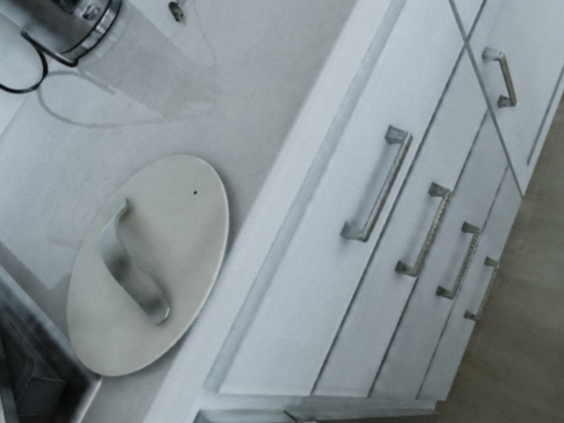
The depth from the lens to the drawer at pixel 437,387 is 87 cm.
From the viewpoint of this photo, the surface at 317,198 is 43 cm away.
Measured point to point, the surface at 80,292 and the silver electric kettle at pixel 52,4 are 45 cm apart.
